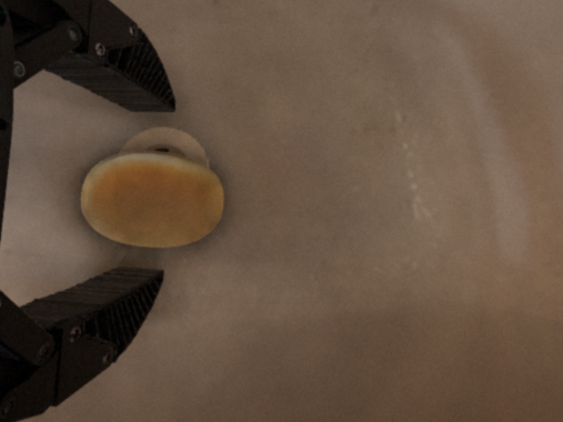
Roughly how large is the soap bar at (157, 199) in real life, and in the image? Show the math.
Actual size ~ 7.7 cm
Endpoints: (81, 199), (224, 199)
Size in pixels = 224 - 81 = 143 px
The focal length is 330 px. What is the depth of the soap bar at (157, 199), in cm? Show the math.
Distance = focal length * actual size / size in pixels = 330 * 7.7 / 143 = 17.8 cm
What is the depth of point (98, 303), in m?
0.124
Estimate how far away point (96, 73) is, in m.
0.129
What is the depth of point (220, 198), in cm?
19.5
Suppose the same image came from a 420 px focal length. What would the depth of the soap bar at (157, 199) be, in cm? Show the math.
Distance = focal length * actual size / size in pixels = 420 * 7.7 / 143 = 22.6 cm
